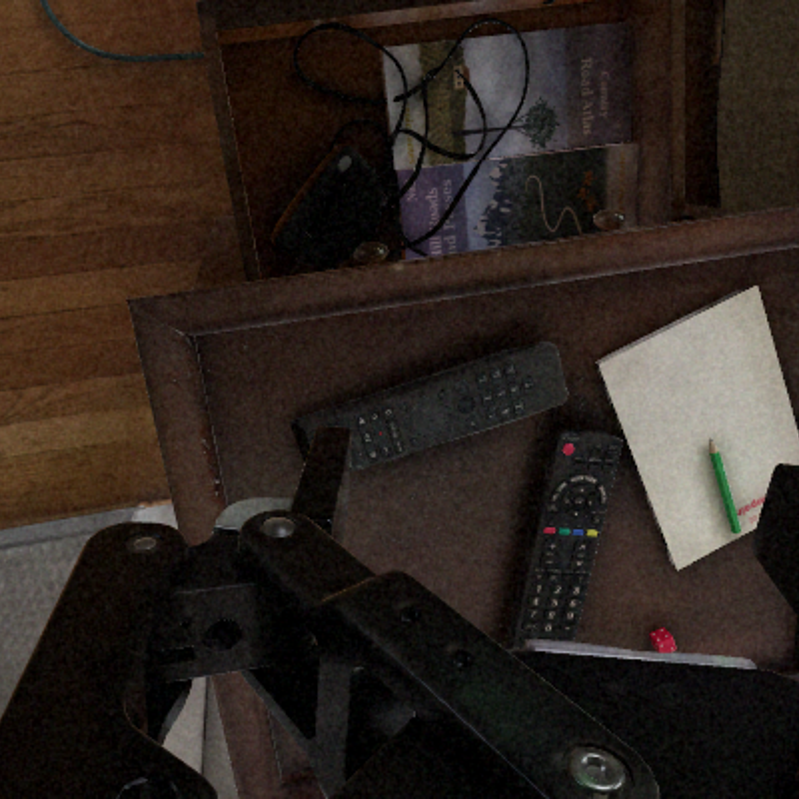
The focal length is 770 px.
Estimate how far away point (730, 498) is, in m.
0.577
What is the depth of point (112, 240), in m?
1.081
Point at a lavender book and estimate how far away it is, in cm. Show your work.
Location: (578, 98)
Edge pixels: (550, 30), (563, 149)
Apparent size = sqrt((563 - 550)^2 + (149 - 30)^2) = 120 px
True size: about 9.8 cm
Distance from the camera = focal length * true size / apparent size = 770 * 9.8 / 120 = 62.9 cm
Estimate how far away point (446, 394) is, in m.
0.503
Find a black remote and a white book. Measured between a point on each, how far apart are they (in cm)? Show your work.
Black remote: pixel (542, 618), depth: about 57.1 cm
White book: pixel (704, 380), depth: about 54.9 cm
Offset across the image: about 20.7 cm
Depth offset = 57.1 - 54.9 = 2.2 cm
Straight-line distance = sqrt(offset across the image^2 + depth offset^2) = sqrt(20.7^2 + 2.2^2) = 20.8 cm
